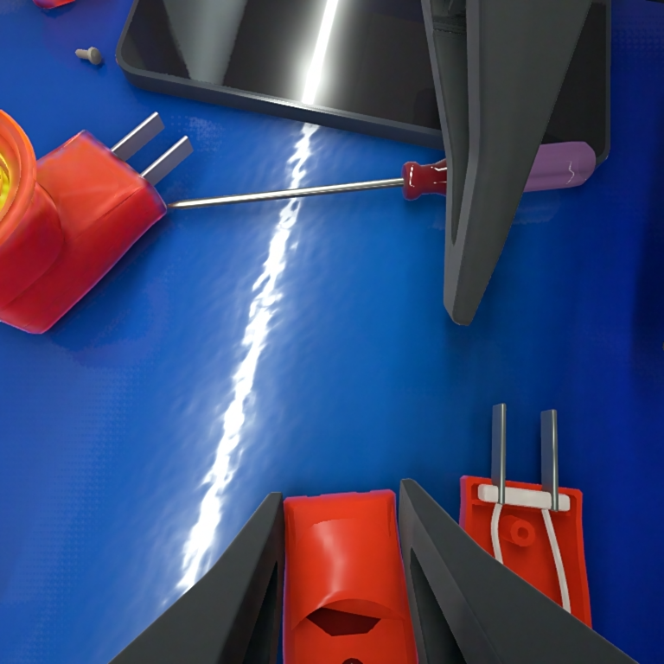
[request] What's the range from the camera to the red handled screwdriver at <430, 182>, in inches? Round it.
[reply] 5 inches
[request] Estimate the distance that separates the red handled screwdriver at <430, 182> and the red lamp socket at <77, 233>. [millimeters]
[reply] 98 millimeters
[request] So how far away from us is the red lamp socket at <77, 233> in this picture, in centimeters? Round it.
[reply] 11 centimeters
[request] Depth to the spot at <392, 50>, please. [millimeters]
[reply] 147 millimeters
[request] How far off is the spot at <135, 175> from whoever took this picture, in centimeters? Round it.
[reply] 12 centimeters
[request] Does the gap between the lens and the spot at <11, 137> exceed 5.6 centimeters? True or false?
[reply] true
